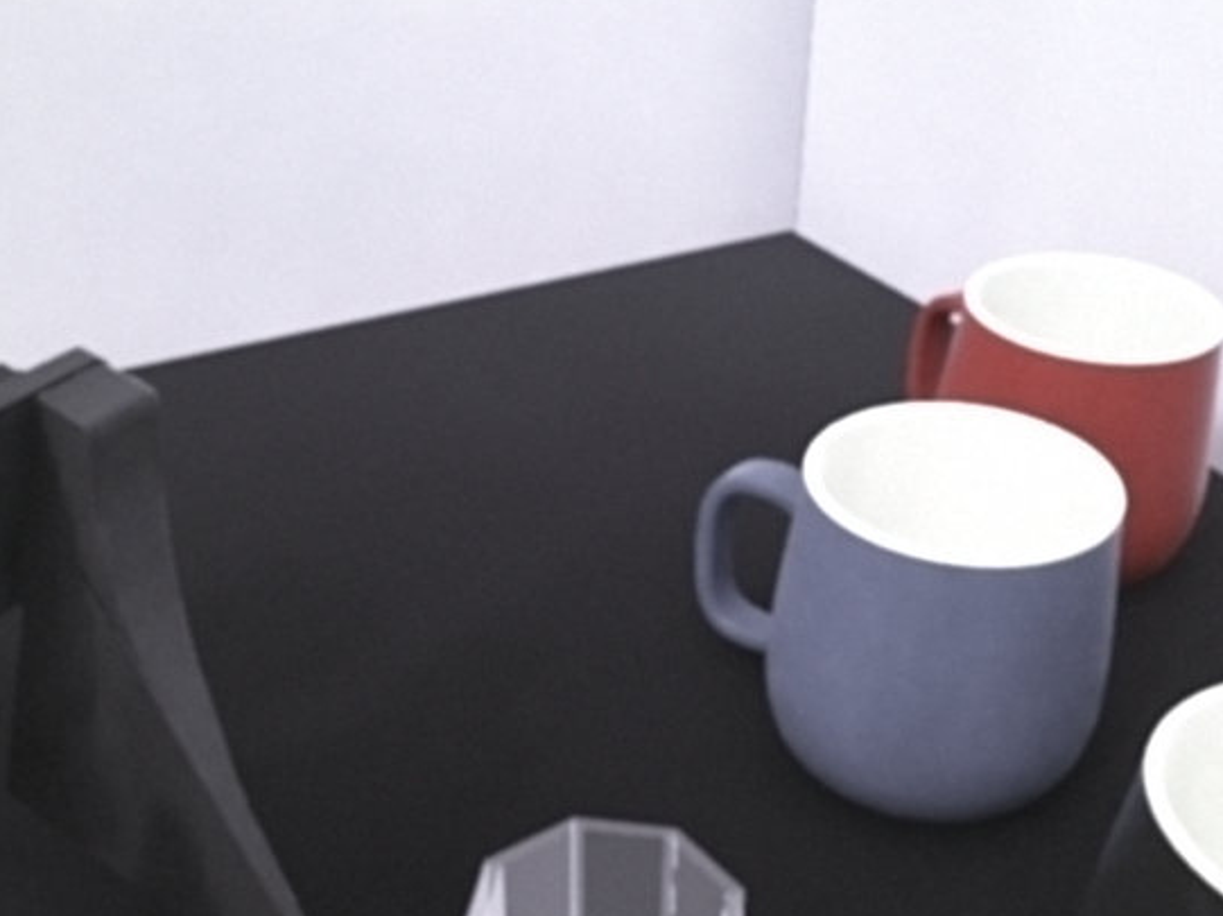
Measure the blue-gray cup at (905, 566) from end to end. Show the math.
Physical size ≈ 11.4 cm
Opposite edges: (884, 813), (919, 405)
Size in the image = sqrt((919 - 884)^2 + (813 - 405)^2) = 409 px
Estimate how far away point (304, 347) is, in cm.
65.8
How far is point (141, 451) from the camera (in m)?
0.28
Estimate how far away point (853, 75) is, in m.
0.71
